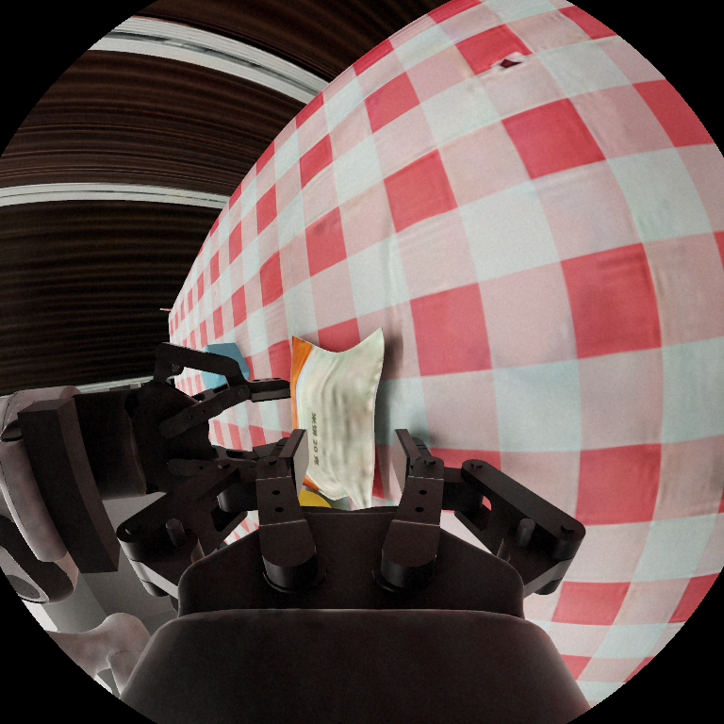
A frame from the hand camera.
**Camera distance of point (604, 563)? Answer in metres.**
0.080m

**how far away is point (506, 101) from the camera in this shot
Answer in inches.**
3.5in

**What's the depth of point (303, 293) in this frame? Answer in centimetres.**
21.5cm

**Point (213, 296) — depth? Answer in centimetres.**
36.6cm

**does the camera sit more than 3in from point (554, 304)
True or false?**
true

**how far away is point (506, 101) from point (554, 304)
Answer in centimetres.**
11.1cm

